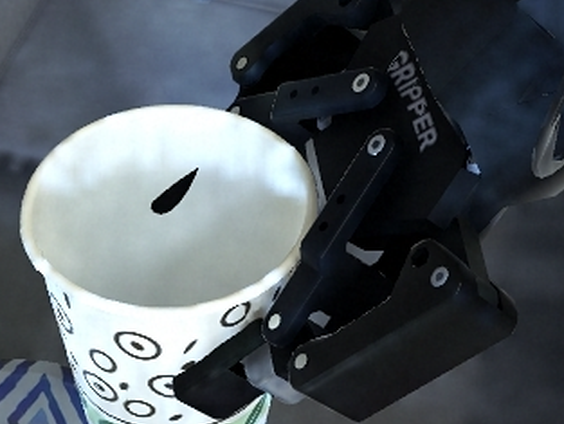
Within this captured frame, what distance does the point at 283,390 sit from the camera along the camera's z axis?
43.8 cm

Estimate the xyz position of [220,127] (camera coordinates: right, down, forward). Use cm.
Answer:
(-1.9, -2.7, 48.2)

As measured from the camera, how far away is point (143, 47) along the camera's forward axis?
934 millimetres

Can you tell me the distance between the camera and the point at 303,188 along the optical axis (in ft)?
1.52

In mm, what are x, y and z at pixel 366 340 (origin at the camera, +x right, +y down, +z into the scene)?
(22, 34, 406)

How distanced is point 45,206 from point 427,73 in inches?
5.09

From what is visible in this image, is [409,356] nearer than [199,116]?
Yes

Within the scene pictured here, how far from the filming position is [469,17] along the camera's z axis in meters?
0.40

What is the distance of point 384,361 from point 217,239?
12.0cm

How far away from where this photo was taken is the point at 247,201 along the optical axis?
0.50 metres

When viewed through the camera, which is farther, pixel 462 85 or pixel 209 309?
pixel 209 309

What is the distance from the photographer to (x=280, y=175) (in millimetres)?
478

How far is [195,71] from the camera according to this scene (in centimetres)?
92.2

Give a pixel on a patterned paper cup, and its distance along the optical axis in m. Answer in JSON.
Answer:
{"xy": [80, 212], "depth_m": 0.488}

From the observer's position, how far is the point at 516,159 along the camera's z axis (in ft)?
1.34

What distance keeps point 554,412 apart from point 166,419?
0.34 meters

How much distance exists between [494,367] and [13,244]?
260 millimetres

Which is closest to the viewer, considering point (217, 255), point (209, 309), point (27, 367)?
point (209, 309)
